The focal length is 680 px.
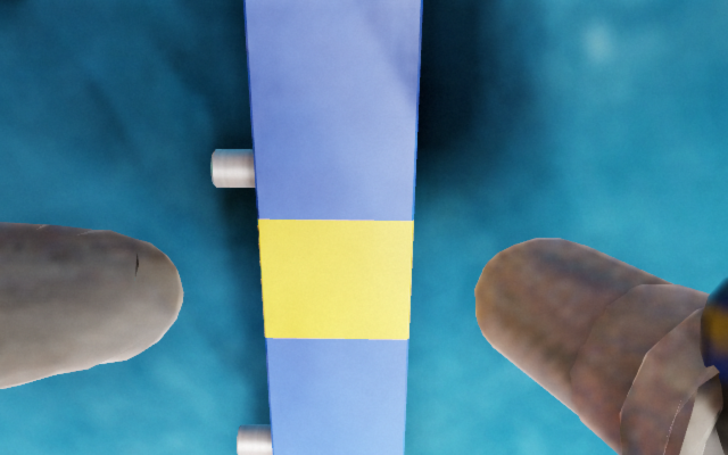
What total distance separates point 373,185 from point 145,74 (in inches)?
1.59

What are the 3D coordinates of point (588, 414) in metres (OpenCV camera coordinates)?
(0.023, 0.019, 0.069)

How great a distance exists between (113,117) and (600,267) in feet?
0.238

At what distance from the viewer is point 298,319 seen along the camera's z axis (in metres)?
0.093

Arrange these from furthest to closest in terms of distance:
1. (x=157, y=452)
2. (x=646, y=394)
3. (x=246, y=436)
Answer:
(x=157, y=452) > (x=246, y=436) > (x=646, y=394)

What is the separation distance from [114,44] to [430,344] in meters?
0.070

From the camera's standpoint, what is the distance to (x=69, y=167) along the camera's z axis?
0.347ft

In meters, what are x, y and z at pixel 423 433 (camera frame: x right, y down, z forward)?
(0.011, 0.039, 0.127)

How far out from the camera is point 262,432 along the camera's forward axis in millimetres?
107

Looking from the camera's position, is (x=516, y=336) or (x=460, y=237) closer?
(x=516, y=336)

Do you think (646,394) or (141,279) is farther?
(141,279)

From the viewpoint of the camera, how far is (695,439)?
0.050m

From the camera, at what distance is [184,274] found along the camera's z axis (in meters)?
0.114

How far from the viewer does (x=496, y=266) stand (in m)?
0.084

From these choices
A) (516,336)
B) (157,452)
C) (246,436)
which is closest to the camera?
(516,336)

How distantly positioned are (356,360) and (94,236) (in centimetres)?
3.9

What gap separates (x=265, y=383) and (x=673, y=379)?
0.082 m

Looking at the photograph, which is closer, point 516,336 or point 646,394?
point 646,394

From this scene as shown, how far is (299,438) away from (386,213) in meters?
0.039

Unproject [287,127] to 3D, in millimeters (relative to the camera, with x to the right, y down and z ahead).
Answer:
(-9, -12, 82)

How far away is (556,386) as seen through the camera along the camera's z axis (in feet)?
0.243

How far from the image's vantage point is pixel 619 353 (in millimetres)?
64

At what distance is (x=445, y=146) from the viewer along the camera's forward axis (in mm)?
104
